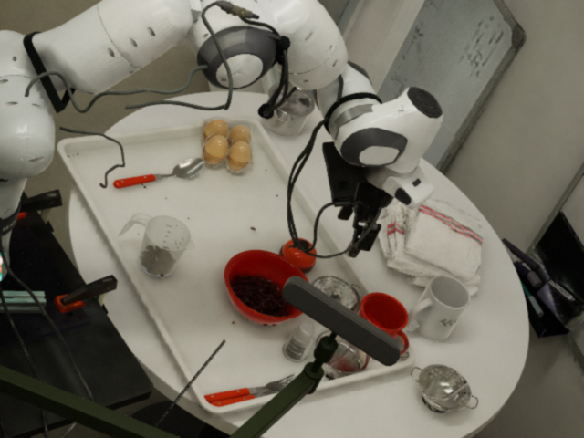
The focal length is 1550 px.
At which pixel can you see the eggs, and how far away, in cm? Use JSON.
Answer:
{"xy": [217, 148], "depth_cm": 294.3}

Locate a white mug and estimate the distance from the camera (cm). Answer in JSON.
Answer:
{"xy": [432, 308], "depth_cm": 281.9}

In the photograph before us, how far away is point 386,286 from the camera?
9.618 feet

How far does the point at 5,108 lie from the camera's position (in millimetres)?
2159

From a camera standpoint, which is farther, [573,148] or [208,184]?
[573,148]

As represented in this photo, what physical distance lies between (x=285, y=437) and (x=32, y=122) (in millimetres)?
747

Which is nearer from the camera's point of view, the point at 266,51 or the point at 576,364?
the point at 266,51

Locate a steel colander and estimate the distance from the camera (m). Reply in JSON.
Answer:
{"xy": [453, 401], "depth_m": 2.762}

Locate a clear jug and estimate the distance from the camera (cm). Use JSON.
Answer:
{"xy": [155, 227], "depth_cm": 274.2}

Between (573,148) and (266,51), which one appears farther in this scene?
(573,148)

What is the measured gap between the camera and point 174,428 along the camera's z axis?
343.2 cm

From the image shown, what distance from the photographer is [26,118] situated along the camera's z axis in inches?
84.82

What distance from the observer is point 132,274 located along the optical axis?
2687mm

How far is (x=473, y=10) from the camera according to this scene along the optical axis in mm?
3531

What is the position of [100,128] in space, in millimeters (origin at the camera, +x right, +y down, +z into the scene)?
(-502, -239, 4073)

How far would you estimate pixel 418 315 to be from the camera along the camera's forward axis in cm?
285.4

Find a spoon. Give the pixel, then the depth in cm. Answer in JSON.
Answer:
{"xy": [181, 169], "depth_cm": 295.3}

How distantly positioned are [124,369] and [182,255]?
38.8cm

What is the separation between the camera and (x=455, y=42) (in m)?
3.586

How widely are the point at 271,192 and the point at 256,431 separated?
3.555 ft

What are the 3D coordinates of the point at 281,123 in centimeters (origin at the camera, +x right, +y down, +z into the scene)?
(-2.1, -19.1, 311.0)

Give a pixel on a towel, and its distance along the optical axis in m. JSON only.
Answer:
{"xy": [428, 229], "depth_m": 2.955}

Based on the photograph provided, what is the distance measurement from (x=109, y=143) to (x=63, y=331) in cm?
55.4
